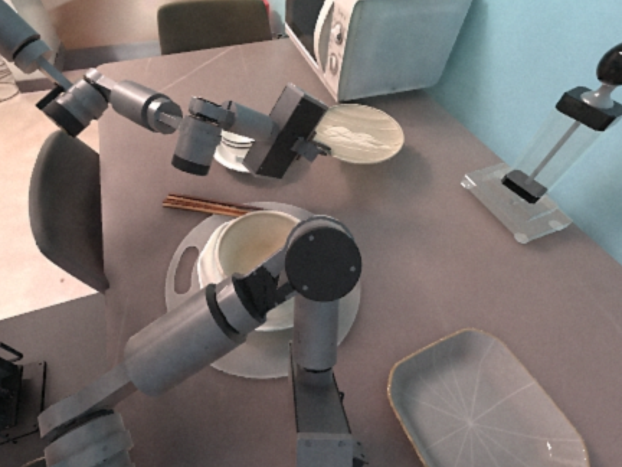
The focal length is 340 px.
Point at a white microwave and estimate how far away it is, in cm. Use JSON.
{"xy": [412, 19], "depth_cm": 78.8}
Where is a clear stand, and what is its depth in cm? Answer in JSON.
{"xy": [579, 130], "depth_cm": 53.7}
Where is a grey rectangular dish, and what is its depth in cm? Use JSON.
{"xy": [539, 459], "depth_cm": 43.2}
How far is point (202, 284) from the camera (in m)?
0.535
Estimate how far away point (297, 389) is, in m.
0.314
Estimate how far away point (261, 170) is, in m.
0.589
